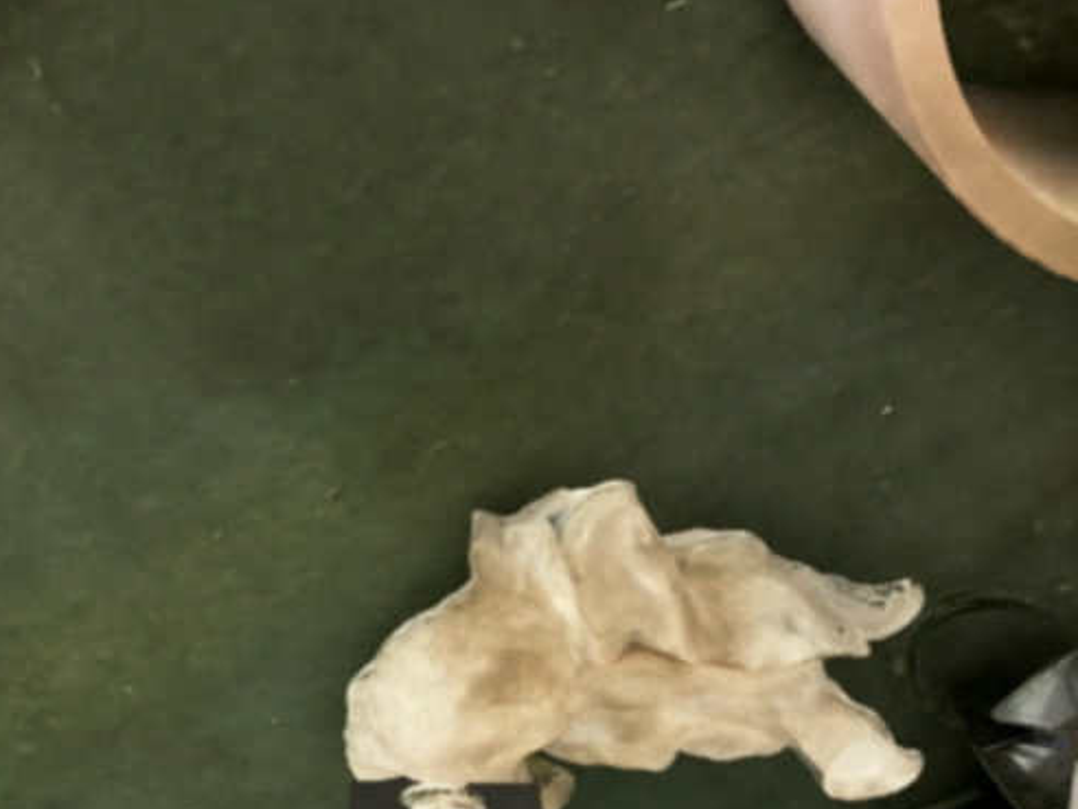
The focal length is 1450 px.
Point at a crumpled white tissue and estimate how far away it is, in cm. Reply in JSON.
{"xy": [603, 639], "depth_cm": 18.5}
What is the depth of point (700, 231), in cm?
20.7
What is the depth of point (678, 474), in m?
0.225
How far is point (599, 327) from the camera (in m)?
0.213
